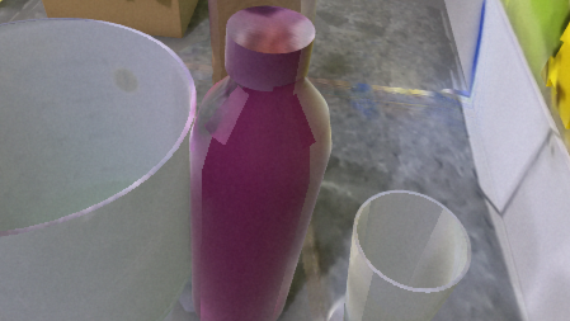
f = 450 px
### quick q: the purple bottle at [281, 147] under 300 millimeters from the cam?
Yes

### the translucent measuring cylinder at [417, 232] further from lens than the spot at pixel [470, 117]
No

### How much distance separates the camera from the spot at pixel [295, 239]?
Seen from the camera, the spot at pixel [295, 239] lies at a depth of 195 millimeters.

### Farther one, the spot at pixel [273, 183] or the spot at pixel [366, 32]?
Between the spot at pixel [273, 183] and the spot at pixel [366, 32], the object deeper in the scene is the spot at pixel [366, 32].

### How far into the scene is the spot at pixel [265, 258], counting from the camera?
From the viewpoint of this photo, the spot at pixel [265, 258] is 194 millimeters away.

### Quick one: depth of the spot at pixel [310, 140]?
The spot at pixel [310, 140] lies at roughly 156 millimeters from the camera.

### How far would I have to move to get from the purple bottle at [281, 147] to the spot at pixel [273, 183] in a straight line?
The distance from the purple bottle at [281, 147] to the spot at pixel [273, 183] is 14 millimeters.

